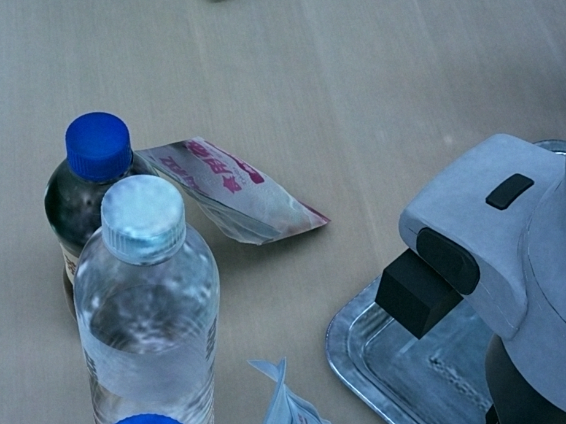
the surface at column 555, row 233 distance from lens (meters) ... 0.32
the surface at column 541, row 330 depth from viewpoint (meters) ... 0.34
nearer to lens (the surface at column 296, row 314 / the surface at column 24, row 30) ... surface at column 296, row 314
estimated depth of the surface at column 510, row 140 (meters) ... 0.40
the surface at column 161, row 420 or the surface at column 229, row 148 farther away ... surface at column 229, row 148
